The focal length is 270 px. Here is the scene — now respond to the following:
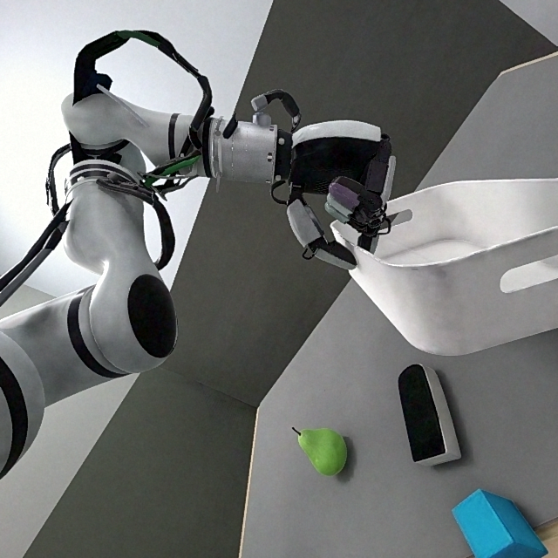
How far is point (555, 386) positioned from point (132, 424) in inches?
51.62

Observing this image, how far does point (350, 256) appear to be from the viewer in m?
0.31

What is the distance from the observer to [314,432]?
19.18 inches

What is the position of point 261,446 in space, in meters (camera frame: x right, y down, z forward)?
(-0.054, 0.531, 0.856)

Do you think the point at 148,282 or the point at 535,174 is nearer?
the point at 148,282

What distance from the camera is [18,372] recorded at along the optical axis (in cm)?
9.9

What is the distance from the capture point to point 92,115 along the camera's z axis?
9.42 inches

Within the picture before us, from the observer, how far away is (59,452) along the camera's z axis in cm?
132.8

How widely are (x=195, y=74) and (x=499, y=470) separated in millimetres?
475

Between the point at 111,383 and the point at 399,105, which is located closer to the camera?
the point at 399,105

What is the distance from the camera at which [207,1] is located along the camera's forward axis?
1.07 meters

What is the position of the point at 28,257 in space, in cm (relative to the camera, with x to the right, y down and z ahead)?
(-15.1, -1.3, 16.3)

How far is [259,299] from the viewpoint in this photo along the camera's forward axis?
1.05m

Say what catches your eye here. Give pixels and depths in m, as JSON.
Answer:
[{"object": "blue cube", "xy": [482, 522], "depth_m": 0.234}, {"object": "green pear", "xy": [314, 442], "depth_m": 0.473}, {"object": "blackboard eraser", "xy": [432, 411], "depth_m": 0.334}]

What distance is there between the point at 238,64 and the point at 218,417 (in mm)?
1597

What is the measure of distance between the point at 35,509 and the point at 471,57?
2201 millimetres

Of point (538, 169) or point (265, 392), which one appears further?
point (265, 392)

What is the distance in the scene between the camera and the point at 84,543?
2.658 ft
